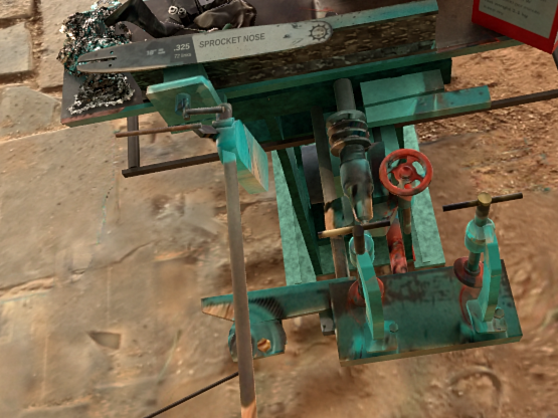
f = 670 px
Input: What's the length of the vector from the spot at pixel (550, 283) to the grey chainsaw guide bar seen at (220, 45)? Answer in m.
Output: 1.34 meters
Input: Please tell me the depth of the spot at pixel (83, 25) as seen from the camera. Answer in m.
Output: 1.63 meters
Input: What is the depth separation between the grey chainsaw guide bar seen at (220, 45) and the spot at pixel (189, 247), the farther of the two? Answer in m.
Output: 1.00 meters
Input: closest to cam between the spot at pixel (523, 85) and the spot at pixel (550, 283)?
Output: The spot at pixel (550, 283)
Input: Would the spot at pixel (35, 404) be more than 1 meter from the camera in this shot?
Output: Yes
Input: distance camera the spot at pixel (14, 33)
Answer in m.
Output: 3.01 meters
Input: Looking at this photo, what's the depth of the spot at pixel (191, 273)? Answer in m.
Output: 2.30 meters
